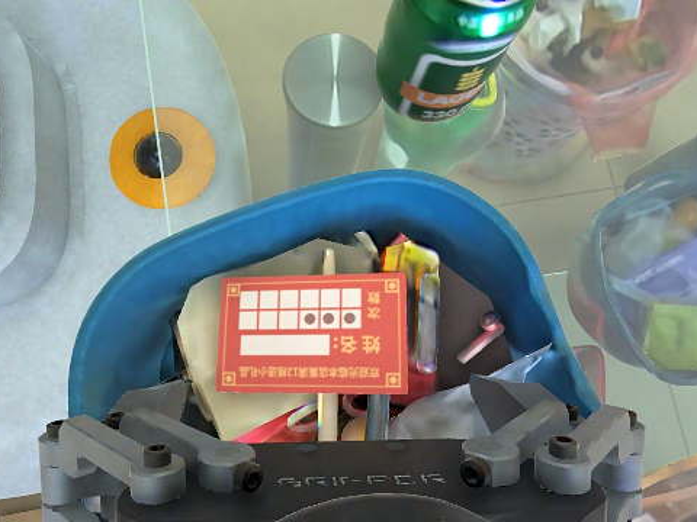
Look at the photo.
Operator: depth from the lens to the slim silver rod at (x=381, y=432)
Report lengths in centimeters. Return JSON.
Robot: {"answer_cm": 26.9}
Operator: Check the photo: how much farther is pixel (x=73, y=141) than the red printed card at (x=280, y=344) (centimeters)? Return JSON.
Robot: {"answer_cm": 23.9}
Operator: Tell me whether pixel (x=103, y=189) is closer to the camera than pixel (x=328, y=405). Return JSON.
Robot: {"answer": false}
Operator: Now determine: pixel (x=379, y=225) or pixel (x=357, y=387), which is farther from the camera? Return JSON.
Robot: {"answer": "pixel (x=379, y=225)"}
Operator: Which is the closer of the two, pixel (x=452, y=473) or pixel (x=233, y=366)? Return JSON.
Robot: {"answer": "pixel (x=452, y=473)"}
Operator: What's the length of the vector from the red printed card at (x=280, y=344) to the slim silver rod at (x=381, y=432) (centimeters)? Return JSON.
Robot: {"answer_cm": 6.0}
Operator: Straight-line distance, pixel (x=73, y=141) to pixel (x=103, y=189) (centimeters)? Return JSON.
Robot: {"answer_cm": 5.0}
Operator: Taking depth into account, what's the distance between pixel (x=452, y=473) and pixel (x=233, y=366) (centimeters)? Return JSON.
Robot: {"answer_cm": 17.7}
